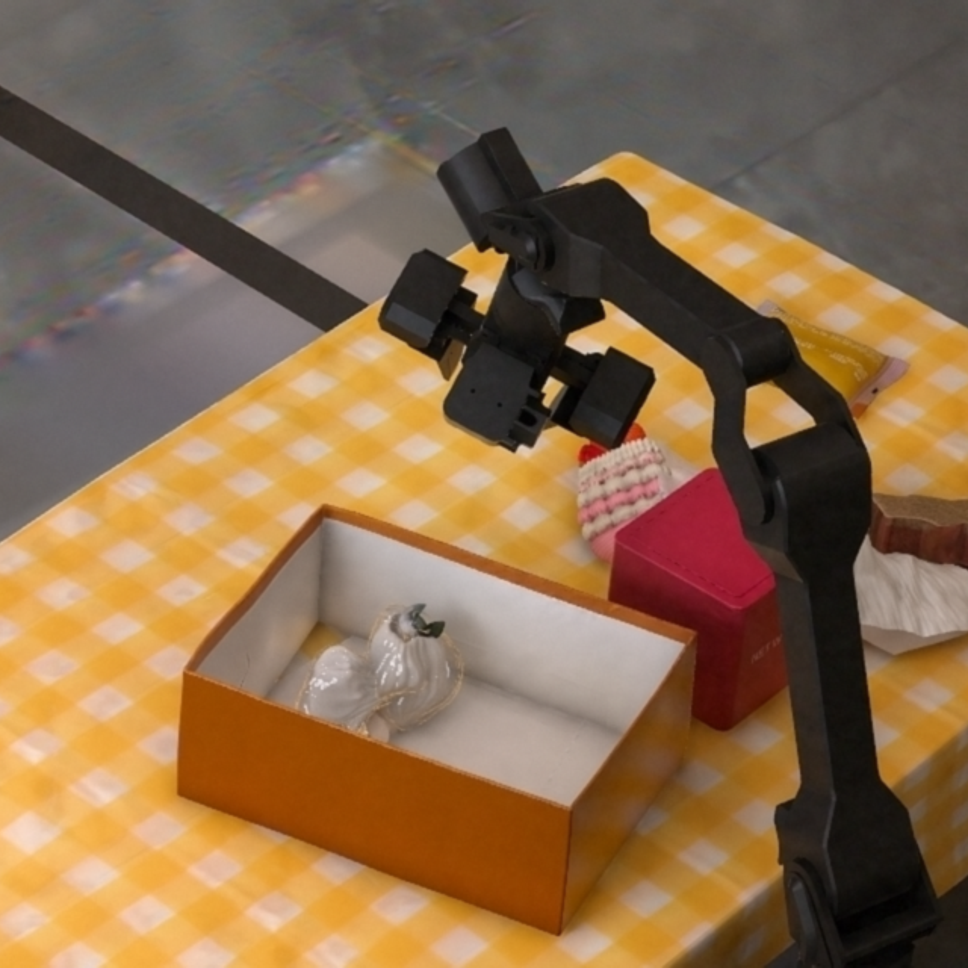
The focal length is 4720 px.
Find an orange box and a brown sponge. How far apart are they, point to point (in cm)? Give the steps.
Orange box: at (592, 746), depth ≈ 325.3 cm
Brown sponge: at (967, 531), depth ≈ 340.6 cm
Gap across the image ≈ 31.0 cm
Depth gap = 340.6 − 325.3 = 15.3 cm
Straight-line distance = √(gap across the image² + depth gap²) = √(31.0² + 15.3²) = 34.6 cm
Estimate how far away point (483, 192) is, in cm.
310.6
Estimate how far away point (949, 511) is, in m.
3.42
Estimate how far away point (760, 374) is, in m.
2.91
